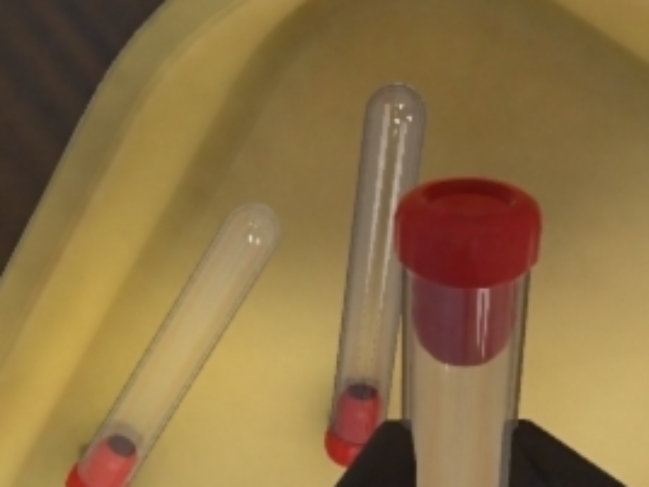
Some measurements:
> The red capped test tube near [110, 451] sideways from the fingers: how far? Measure in cm. A rough figure will do.
7 cm to the left
> What is the forward (approach-axis) distance from the jaw tips to the red capped test tube near [110, 451]? Measure in cm. A rough figure will do.
Approximately 7 cm
